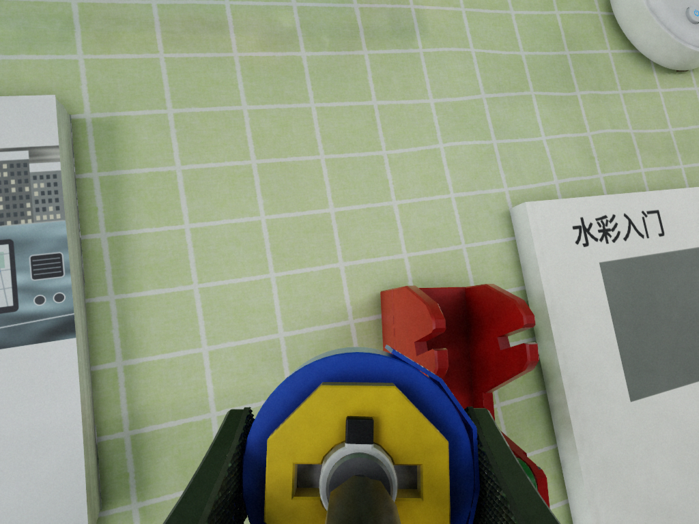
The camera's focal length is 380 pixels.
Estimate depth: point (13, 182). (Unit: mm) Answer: Approx. 201 mm.
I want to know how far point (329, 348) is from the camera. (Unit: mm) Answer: Approx. 249 mm.
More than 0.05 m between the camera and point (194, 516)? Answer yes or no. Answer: Yes.
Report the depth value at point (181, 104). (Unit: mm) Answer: Approx. 249 mm.
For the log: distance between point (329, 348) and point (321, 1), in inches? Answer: Approx. 10.1 in.
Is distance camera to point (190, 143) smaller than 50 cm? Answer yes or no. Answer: Yes.
